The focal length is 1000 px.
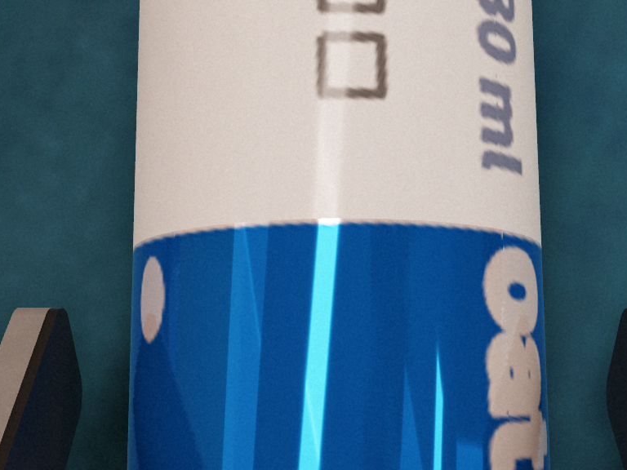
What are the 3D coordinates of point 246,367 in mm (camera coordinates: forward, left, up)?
(130, 9, -17)

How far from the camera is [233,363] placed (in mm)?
131

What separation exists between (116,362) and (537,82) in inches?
3.94

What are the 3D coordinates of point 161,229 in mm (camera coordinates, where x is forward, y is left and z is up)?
(143, 22, 1)

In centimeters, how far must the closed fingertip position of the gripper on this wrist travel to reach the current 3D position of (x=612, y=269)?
6.3

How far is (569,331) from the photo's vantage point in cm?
19.3

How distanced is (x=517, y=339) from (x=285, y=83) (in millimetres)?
48

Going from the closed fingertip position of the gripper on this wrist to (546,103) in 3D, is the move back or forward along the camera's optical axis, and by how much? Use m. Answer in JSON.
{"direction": "forward", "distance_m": 0.037}

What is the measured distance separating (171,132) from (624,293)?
0.10 meters

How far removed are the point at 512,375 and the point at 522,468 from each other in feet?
0.04

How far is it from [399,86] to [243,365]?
0.140 ft

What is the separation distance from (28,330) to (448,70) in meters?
0.07

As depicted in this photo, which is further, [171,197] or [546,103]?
[546,103]

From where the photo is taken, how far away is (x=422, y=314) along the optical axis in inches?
5.14

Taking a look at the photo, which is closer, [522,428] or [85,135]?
[522,428]

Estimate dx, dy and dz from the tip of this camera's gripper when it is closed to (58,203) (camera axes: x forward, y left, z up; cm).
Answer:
(3.6, 5.5, 2.1)

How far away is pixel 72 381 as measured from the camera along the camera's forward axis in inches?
6.22

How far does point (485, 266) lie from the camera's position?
137mm

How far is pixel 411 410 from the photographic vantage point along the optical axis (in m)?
0.13

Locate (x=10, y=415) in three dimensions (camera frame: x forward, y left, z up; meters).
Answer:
(0.133, 0.040, -0.024)

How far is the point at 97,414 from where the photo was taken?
0.19 metres

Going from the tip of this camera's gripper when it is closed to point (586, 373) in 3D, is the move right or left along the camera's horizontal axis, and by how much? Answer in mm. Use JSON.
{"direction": "right", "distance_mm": 47}

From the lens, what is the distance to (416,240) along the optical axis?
0.13m

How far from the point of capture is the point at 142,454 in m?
0.14
